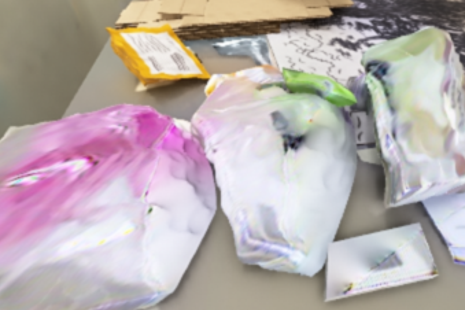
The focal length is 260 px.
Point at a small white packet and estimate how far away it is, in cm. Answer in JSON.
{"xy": [347, 270], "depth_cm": 17.6}
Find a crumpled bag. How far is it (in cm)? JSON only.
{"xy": [432, 140], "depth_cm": 19.8}
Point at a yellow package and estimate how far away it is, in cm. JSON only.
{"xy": [162, 56], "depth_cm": 33.2}
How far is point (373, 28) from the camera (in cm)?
43.6
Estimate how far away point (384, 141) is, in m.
0.18
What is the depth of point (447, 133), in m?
0.20
